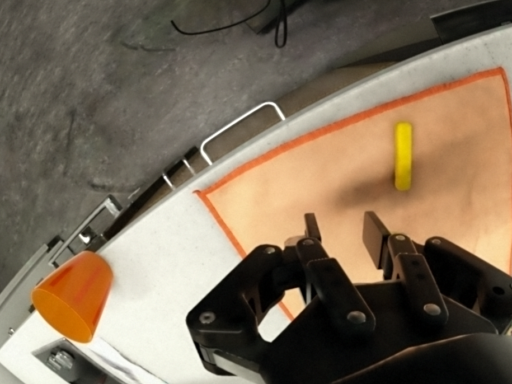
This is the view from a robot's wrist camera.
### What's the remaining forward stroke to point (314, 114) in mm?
37 millimetres in the pointing direction.

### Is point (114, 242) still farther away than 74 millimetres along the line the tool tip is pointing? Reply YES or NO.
NO.

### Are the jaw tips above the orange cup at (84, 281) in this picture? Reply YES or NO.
YES.

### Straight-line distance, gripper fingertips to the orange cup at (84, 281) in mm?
235 millimetres from the fingertips.

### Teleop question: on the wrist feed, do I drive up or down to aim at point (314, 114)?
It has to go up to point at point (314, 114).

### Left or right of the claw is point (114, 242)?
For point (114, 242), it's left.

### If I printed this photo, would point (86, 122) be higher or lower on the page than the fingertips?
Point (86, 122) is higher in the photo.

